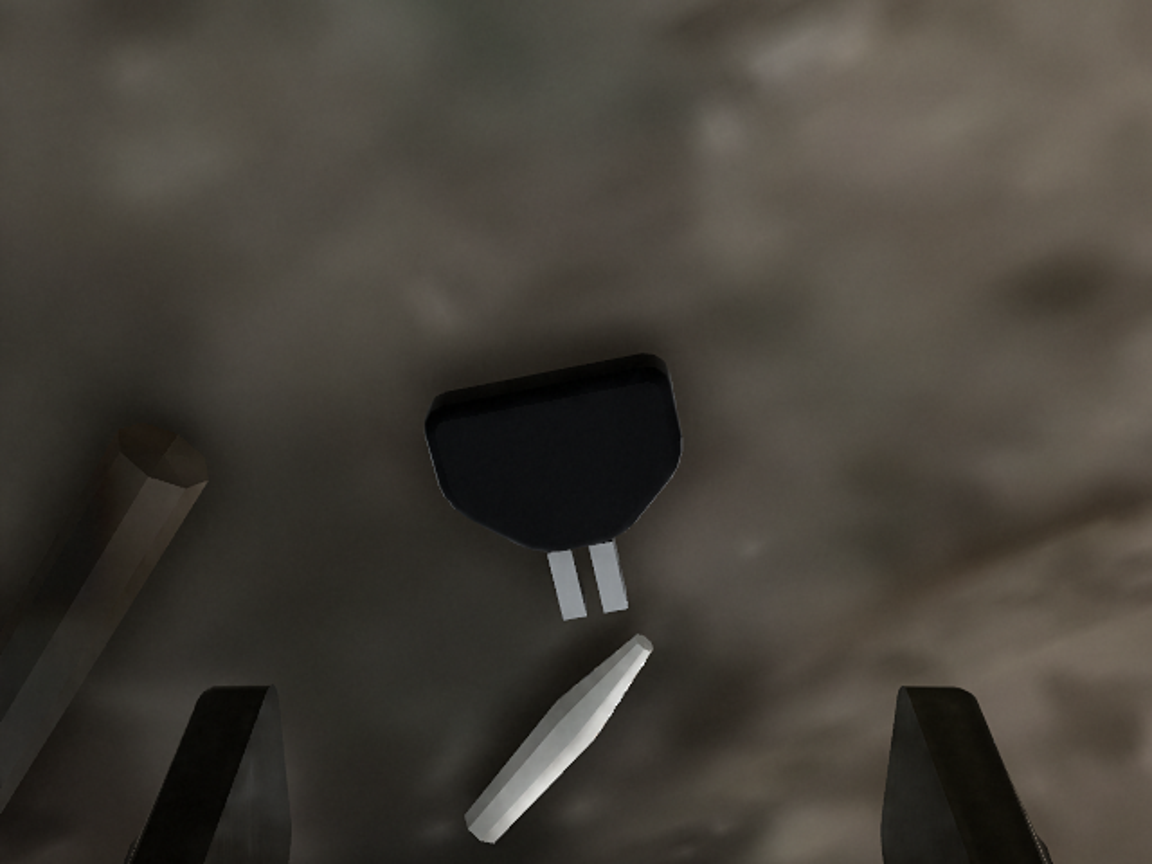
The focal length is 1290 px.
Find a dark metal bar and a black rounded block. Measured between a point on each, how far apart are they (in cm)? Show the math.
Dark metal bar: at (117, 495), depth: about 20.2 cm
Black rounded block: at (522, 477), depth: about 20.6 cm
Offset across the image: about 6.3 cm
Depth offset = 20.6 - 20.2 = 0.4 cm
Straight-line distance = sqrt(offset across the image^2 + depth offset^2) = sqrt(6.3^2 + 0.4^2) = 6.3 cm
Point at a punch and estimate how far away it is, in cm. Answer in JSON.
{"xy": [513, 783], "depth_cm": 23.2}
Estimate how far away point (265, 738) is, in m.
0.125
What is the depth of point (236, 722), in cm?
12.1
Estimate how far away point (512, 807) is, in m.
0.233
